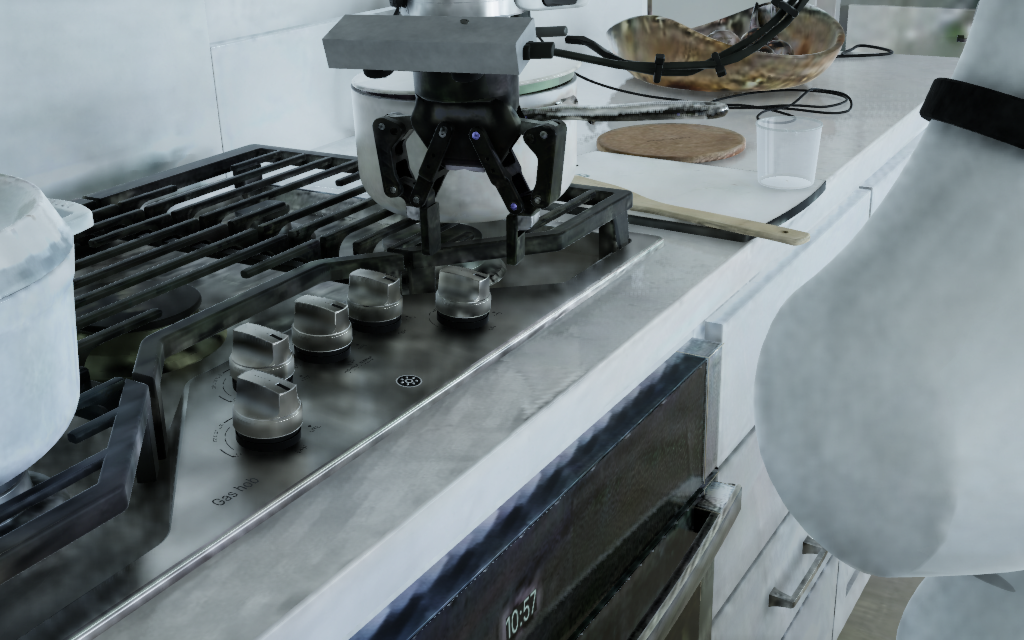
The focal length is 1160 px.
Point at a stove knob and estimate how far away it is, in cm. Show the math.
Position in the image: (473, 298)
Edges: (438, 290), (490, 294)
Span in the image = sqrt((490 - 438)^2 + (294 - 290)^2) = 52 px
Actual span ≈ 4.0 cm
Depth = focal length * actual span / span in the image = 1160 * 4.0 / 52 = 89.2 cm
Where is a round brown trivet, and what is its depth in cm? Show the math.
Position in the image: (714, 148)
Edges: (599, 136), (745, 147)
Span in the image = sqrt((745 - 599)^2 + (147 - 136)^2) = 146 px
Actual span ≈ 18.4 cm
Depth = focal length * actual span / span in the image = 1160 * 18.4 / 146 = 146.2 cm
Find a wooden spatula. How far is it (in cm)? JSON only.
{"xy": [671, 211], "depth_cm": 113.1}
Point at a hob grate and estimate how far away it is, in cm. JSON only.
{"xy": [321, 273], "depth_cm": 91.9}
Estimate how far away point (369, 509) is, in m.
0.661
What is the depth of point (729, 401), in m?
1.166
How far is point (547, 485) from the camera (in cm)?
85.1
